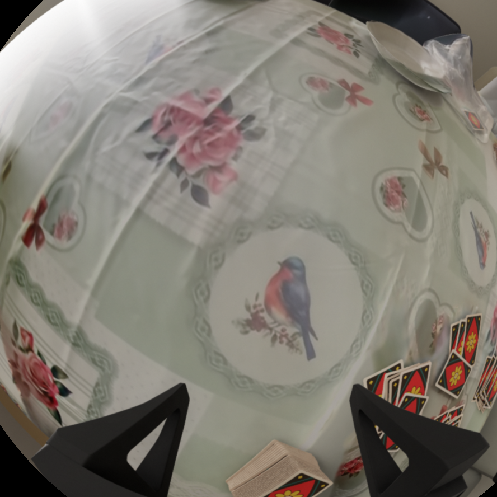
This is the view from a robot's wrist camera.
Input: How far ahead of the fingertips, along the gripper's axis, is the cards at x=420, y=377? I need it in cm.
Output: 8 cm more.
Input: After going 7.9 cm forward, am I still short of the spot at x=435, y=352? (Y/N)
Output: Y
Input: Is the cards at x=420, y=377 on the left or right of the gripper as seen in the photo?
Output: Right!
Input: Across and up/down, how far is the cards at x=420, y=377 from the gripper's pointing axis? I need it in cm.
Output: Move the gripper 18 cm right and 9 cm down.
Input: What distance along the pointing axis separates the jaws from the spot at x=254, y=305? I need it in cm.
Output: Still 9 cm.
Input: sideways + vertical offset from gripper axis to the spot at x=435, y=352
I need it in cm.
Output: To center the spot at x=435, y=352 on the tool axis, the gripper moves 21 cm right and 7 cm down.
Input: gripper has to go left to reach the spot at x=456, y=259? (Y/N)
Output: N
